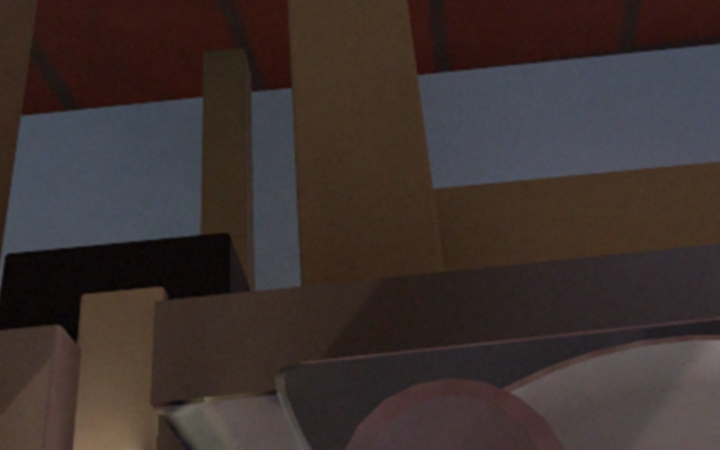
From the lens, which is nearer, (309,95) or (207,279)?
(207,279)

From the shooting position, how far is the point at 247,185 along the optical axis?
1.022m

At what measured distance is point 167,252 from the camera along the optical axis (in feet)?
0.923

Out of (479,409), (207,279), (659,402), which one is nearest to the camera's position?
(479,409)

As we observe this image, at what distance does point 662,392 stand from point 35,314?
0.623 feet

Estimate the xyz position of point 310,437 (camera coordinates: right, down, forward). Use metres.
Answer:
(-0.012, 0.050, 0.211)

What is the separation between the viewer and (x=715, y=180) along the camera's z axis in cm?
33.7

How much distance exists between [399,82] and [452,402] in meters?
0.279

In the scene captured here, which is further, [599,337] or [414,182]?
[414,182]

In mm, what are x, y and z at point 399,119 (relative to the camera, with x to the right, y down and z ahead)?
(15, -40, 344)

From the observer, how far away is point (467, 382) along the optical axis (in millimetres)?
88

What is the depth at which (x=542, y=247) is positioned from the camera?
327mm

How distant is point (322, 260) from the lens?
0.313 meters

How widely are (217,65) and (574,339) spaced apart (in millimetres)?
943

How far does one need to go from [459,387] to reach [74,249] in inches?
8.69

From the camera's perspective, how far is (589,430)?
15.6cm

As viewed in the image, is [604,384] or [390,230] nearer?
[604,384]

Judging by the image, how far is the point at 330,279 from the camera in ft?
1.014

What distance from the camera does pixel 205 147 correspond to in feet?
3.421

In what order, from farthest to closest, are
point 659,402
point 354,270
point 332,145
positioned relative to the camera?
point 332,145 → point 354,270 → point 659,402

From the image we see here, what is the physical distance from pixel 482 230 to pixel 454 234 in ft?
0.035

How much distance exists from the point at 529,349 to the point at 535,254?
111 mm

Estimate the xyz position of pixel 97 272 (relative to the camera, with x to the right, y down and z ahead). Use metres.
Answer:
(-0.080, 0.015, 0.279)
